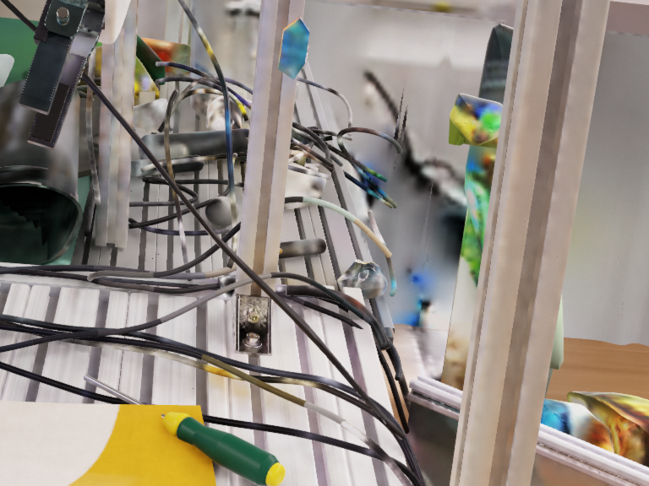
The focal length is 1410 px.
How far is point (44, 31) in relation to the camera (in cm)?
74.8

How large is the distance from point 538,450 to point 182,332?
291 millimetres

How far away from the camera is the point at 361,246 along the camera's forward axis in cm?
143.9

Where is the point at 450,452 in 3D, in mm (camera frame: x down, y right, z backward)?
(170, 102, -1145)

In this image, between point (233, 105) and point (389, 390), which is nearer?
point (233, 105)

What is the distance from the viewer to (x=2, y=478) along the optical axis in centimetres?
88.4

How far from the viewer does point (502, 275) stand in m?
0.59

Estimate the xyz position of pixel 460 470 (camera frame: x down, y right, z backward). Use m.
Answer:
(0.104, 0.062, -0.644)

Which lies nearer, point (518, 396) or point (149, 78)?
point (518, 396)

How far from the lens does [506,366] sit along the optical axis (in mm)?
614

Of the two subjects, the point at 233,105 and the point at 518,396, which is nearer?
the point at 518,396

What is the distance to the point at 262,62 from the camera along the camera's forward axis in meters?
1.03

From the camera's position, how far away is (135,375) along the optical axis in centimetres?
103.2

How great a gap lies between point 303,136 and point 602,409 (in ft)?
1.48

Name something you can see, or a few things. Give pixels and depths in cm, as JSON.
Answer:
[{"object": "screwdriver", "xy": [246, 455], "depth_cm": 90.8}]

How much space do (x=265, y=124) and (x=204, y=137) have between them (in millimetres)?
566

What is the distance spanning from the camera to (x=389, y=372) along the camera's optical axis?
1.14m

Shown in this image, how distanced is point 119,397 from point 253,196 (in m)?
0.19
